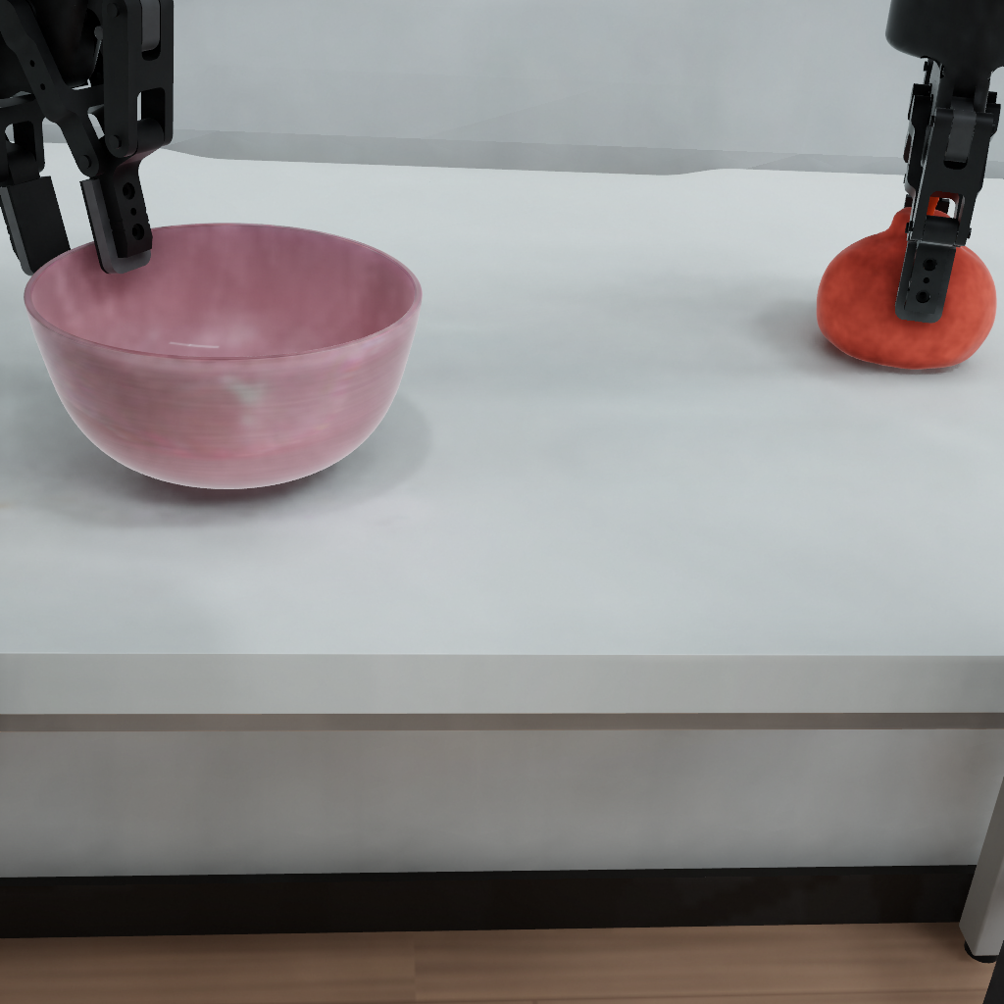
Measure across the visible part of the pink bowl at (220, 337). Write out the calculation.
Physical span ≈ 13.1 cm
Edges: (42, 355), (408, 355)
Apparent span = 408 − 42 = 366 px
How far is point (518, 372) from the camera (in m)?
0.666
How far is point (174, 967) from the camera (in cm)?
127.7
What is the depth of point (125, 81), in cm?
50.7
